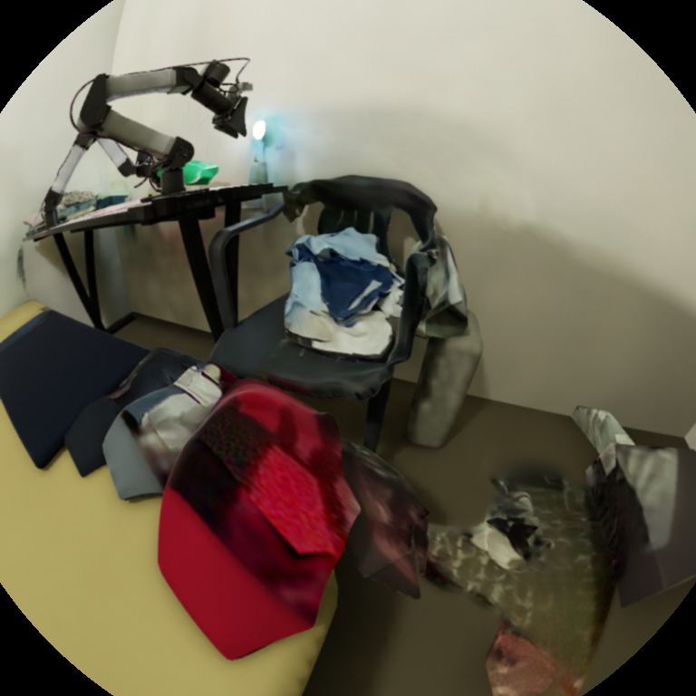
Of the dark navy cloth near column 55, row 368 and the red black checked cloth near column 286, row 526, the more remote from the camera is the dark navy cloth.
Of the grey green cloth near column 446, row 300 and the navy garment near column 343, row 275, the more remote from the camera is the navy garment.
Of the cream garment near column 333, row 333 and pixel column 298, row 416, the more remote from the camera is the cream garment near column 333, row 333.
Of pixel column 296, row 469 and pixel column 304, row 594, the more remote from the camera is pixel column 296, row 469.
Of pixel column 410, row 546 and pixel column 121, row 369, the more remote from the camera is pixel column 121, row 369.
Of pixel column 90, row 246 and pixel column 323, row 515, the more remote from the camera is pixel column 90, row 246.
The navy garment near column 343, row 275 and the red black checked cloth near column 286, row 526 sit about 613 millimetres from each other.
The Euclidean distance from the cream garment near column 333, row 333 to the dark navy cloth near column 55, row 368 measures 696 millimetres.
